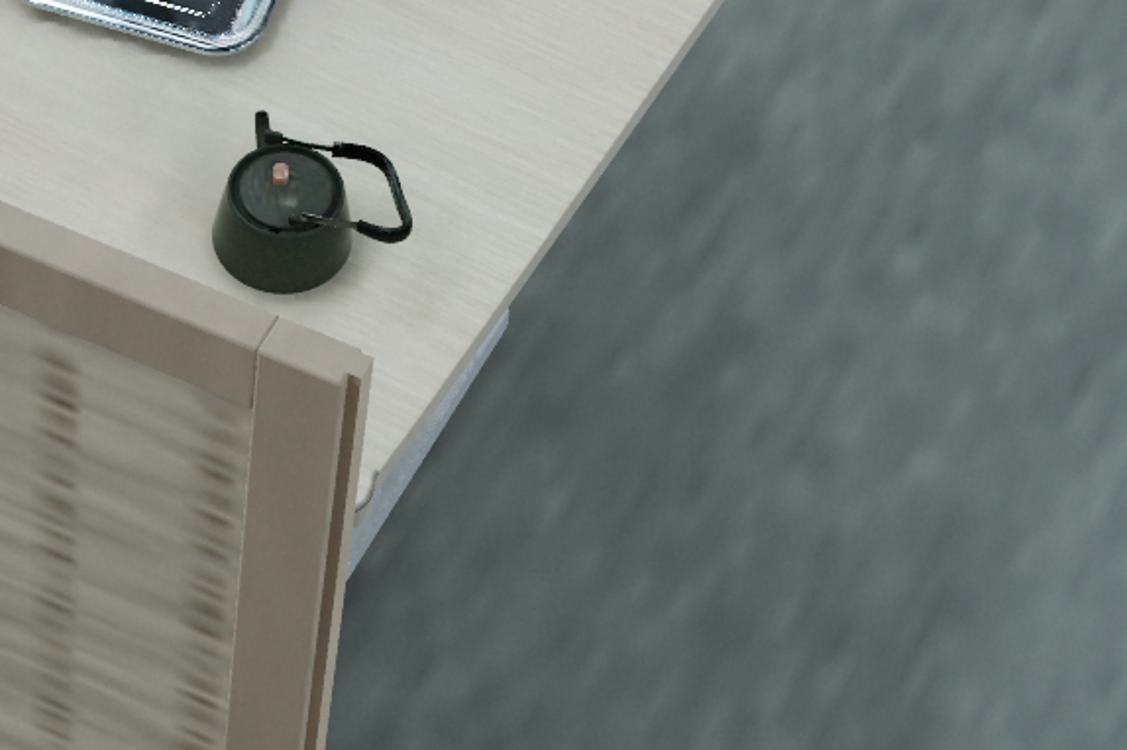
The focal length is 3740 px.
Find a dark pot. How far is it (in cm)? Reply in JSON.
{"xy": [319, 262], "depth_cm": 253.3}
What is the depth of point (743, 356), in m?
3.43
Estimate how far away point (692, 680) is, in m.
3.22
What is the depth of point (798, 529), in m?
3.33
